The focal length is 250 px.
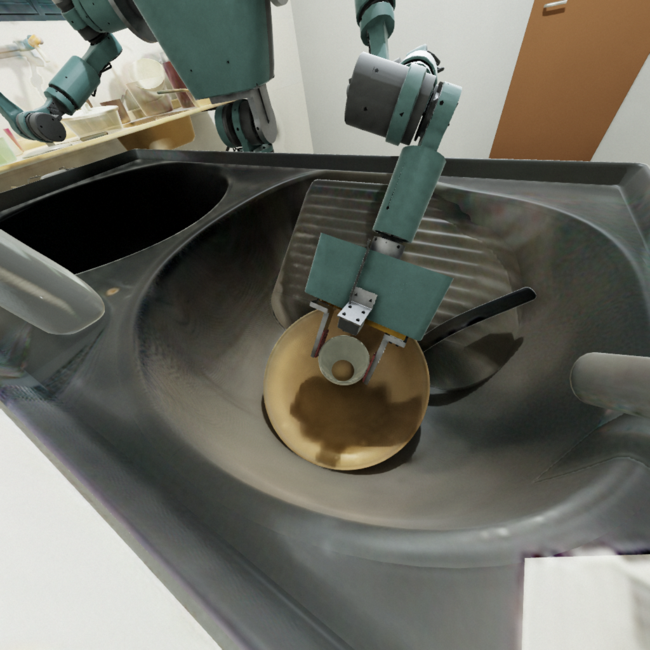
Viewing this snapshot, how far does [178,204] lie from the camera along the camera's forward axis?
0.699m

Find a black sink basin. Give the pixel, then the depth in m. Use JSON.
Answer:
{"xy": [152, 209], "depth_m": 0.693}

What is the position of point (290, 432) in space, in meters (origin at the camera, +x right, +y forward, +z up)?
(-0.048, 0.347, -0.150)

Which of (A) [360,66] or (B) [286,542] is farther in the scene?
(A) [360,66]

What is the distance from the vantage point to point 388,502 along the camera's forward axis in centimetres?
24.5

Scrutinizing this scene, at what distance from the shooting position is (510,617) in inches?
3.99

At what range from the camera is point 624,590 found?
0.102 meters

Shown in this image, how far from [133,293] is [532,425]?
1.455 ft

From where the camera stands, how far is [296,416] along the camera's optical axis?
14.53 inches

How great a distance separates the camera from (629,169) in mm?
311

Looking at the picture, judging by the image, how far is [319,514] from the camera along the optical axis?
13.5cm

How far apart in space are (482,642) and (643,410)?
0.138 m

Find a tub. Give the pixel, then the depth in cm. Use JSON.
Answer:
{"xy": [107, 122], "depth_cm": 108.0}

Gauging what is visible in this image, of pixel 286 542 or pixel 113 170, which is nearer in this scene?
pixel 286 542

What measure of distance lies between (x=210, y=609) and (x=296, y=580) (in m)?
0.036

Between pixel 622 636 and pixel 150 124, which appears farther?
pixel 150 124

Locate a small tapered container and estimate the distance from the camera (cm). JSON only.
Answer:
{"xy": [348, 348], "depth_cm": 36.6}

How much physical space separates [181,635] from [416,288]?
0.894ft

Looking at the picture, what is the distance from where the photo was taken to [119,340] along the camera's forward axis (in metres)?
0.233

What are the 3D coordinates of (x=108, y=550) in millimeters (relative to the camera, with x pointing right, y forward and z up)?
(-98, 113, -102)
